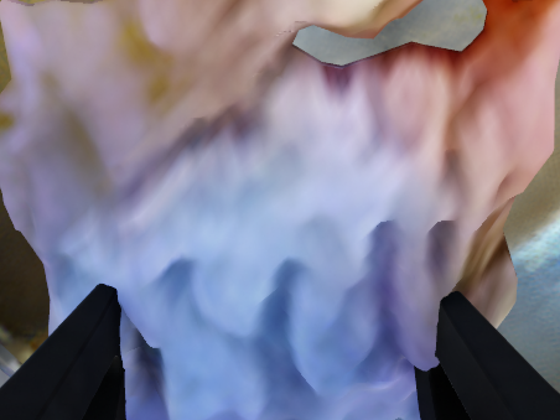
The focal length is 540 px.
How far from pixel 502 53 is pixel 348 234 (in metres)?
0.037

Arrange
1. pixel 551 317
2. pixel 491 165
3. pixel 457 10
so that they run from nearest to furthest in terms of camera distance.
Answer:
pixel 491 165, pixel 457 10, pixel 551 317

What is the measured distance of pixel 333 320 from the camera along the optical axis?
0.087 meters

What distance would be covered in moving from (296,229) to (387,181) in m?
0.016

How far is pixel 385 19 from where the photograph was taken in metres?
0.080

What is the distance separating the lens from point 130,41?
3.36 inches

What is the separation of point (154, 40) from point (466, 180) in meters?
0.052

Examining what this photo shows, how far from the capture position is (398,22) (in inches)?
8.47

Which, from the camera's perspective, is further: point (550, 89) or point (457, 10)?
point (457, 10)

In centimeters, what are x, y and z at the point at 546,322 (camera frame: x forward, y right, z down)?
(24.7, 12.1, 5.1)

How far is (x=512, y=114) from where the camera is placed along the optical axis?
8.3 cm

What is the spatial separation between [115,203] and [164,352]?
0.085 feet

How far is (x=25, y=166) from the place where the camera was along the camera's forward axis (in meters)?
0.095

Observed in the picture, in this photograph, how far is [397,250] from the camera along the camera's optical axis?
0.282 feet

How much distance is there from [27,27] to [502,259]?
0.288 ft

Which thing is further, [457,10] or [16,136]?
[457,10]

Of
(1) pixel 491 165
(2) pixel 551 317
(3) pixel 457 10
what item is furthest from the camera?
(2) pixel 551 317

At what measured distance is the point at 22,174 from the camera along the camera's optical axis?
96 millimetres

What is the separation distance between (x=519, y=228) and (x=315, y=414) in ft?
0.637

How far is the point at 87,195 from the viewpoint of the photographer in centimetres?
9.4

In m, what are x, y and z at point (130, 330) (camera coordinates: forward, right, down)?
(0.091, -0.025, 0.020)

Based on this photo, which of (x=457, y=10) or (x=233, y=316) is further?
(x=457, y=10)

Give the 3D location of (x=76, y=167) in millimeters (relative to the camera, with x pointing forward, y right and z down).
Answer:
(94, -35, -7)
